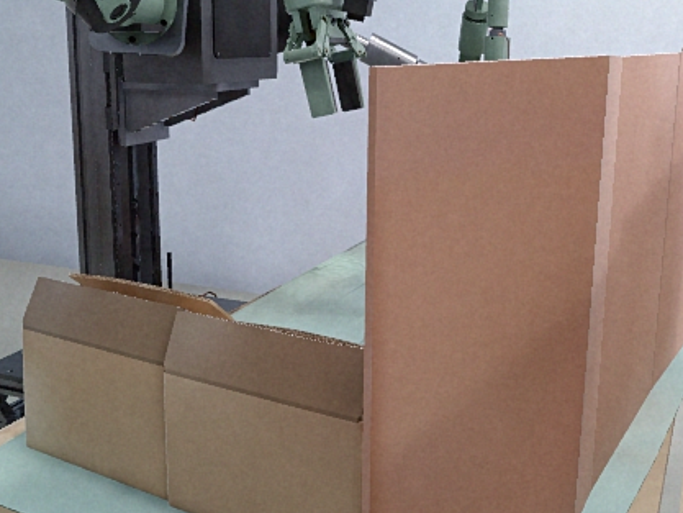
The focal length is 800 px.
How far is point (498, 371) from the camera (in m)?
0.602
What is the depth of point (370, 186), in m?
0.515
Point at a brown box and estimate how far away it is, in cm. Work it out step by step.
Pixel: (85, 354)
Opposite edges: (74, 465), (142, 283)
Size in pixels = √((142 − 74)² + (465 − 283)²) = 194 px
Real size ≈ 19.5 cm
Depth = focal length × real size / size in pixels = 800 × 19.5 / 194 = 80.4 cm
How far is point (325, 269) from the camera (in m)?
1.533
